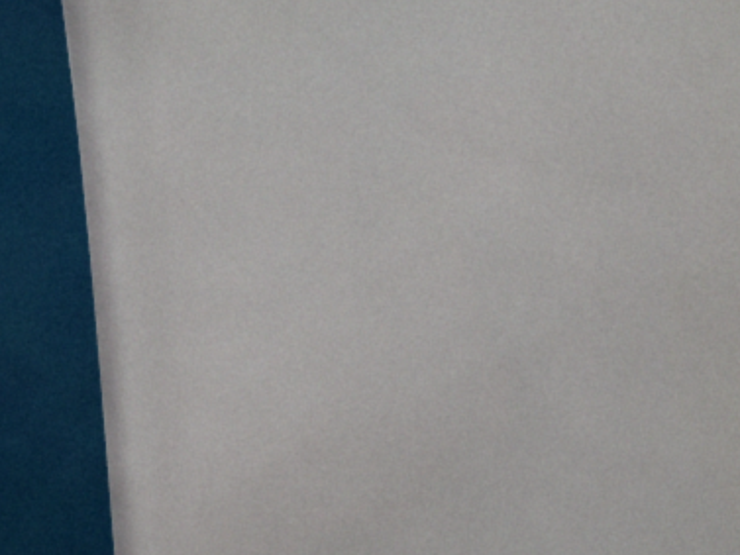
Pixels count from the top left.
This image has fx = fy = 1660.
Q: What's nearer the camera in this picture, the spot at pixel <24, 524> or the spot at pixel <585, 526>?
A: spot at pixel <585, 526>
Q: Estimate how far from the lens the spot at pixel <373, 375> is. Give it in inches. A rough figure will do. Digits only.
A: 5
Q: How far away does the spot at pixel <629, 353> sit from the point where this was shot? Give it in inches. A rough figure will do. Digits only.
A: 5
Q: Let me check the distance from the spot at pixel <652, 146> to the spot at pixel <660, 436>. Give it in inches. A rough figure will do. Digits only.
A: 1
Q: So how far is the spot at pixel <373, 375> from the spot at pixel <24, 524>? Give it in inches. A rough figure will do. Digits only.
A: 7
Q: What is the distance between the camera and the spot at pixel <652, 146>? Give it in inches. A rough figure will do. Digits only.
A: 5
